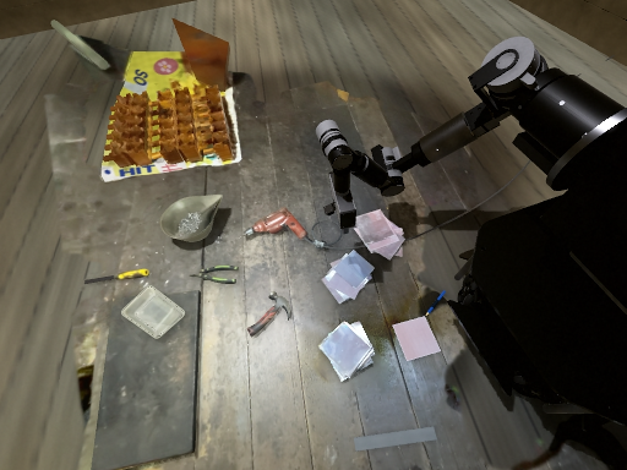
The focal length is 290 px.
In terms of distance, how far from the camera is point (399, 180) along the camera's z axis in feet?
3.03

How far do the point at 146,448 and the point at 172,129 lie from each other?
1339 mm

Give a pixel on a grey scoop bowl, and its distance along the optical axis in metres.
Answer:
(202, 205), 1.240 metres

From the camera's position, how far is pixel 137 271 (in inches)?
44.44

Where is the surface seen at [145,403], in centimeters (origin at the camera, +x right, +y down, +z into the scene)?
(-51.5, 51.5, 89.4)

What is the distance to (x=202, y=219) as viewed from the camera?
4.175 feet

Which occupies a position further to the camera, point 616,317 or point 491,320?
point 491,320

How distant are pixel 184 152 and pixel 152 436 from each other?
1135mm

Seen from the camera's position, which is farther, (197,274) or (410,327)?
(197,274)

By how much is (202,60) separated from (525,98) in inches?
75.68

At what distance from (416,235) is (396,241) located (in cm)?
9.6

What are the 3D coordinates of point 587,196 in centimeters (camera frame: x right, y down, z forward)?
(49.0, -6.9, 52.3)

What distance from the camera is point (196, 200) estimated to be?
1230 mm

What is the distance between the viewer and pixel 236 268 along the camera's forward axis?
3.688ft

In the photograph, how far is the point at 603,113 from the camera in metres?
0.51

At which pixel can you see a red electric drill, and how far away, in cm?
(266, 224), 118.1 cm

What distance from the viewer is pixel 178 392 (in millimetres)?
905

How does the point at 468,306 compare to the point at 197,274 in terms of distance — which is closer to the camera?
the point at 468,306

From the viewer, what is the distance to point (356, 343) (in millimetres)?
953
